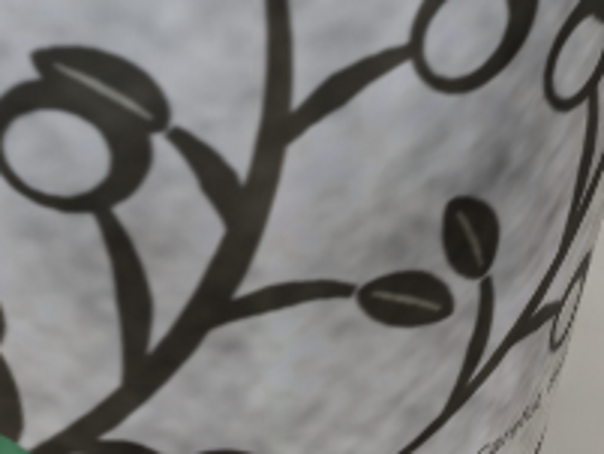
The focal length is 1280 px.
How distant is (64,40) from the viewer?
0.064 meters

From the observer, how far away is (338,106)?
0.227 ft

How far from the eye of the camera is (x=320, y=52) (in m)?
0.067

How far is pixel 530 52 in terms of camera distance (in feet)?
0.243

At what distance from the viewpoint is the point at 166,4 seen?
0.063 m

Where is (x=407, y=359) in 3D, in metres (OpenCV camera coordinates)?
(0.007, 0.009, 0.085)

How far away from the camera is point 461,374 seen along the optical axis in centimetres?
8.9

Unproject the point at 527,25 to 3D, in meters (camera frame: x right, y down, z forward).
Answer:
(0.013, -0.011, 0.072)

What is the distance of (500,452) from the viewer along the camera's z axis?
10.1 cm

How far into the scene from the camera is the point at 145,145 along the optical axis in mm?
68

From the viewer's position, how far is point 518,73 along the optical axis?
0.074 m

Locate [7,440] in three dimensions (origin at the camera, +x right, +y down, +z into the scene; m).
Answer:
(-0.019, 0.014, 0.085)
